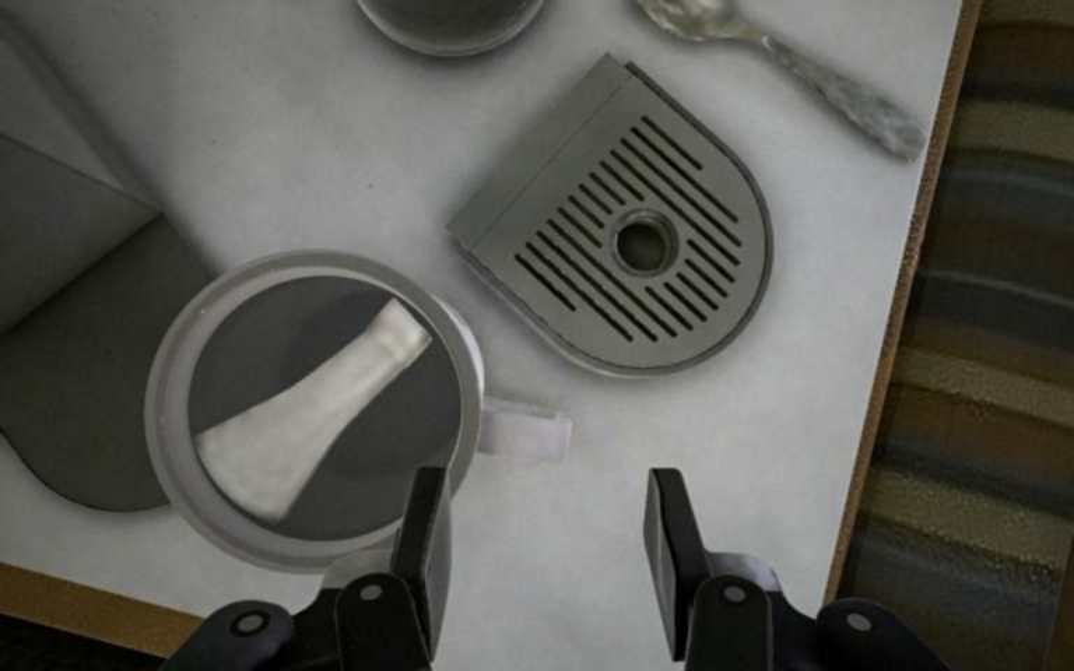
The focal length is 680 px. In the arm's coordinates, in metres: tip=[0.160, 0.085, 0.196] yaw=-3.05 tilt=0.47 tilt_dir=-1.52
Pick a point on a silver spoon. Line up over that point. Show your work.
Silver spoon: pixel (881, 112)
Where the gripper would land: (537, 445)
Offset right in the picture ≈ 0.150 m
Offset up in the picture ≈ 0.146 m
Picture right, in the arm's axes = (cos(yaw), sin(yaw)) = (cos(-3.05), sin(-3.05)) = (-0.996, -0.091)
Picture up, in the arm's axes = (-sin(yaw), cos(yaw)) = (0.091, -0.996)
Move = offset right × picture right + offset up × picture up = 0.150 × (-0.996, -0.091) + 0.146 × (0.091, -0.996) = (-0.136, -0.159) m
Target = tip + move = (0.160, 0.085) + (-0.136, -0.159) = (0.024, -0.074) m
Length of the move = √((-0.136)² + (-0.159)²) = 0.209 m
Lined up before the move (within 0.02 m)? 0.209 ≥ 0.02, so no
